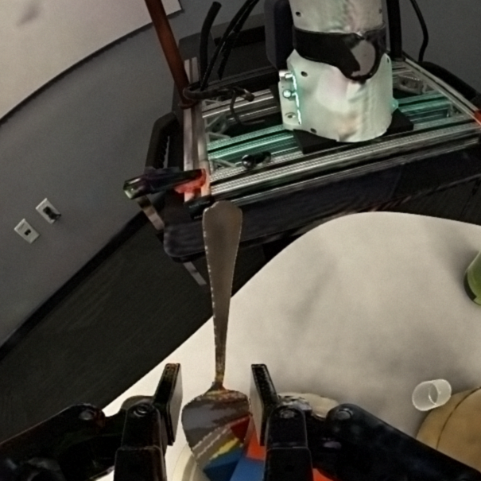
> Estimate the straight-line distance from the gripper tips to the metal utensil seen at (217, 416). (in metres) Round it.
0.06 m
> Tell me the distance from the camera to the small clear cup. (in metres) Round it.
0.15 m
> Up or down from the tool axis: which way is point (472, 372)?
down
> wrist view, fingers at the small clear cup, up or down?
down
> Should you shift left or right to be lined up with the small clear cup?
right
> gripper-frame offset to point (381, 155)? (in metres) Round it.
0.21 m right, 0.16 m up and 0.19 m forward
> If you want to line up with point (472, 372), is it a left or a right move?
right
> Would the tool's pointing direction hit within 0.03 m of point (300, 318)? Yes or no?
no
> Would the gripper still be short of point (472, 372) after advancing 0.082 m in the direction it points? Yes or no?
no
